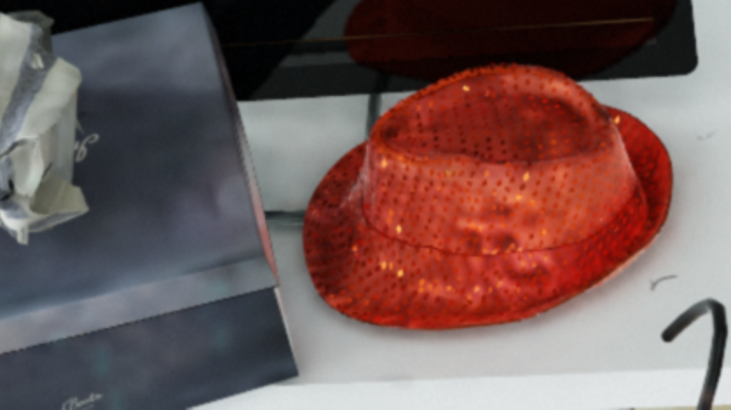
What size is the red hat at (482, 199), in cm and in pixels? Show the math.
Real size ~ 26.1 cm
Opposite edges: (312, 282), (643, 123)
Size in pixels = sqrt((643 - 312)**2 + (282 - 123)**2) = 367 px
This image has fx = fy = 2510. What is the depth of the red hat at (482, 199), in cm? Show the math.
Distance = focal length * real size / size in pixels = 2510 * 26.1 / 367 = 178.5 cm
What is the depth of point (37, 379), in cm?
160.6
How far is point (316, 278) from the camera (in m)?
1.730
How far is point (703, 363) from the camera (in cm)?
163.6
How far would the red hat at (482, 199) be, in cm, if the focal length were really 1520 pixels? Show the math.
Distance = focal length * real size / size in pixels = 1520 * 26.1 / 367 = 108.1 cm
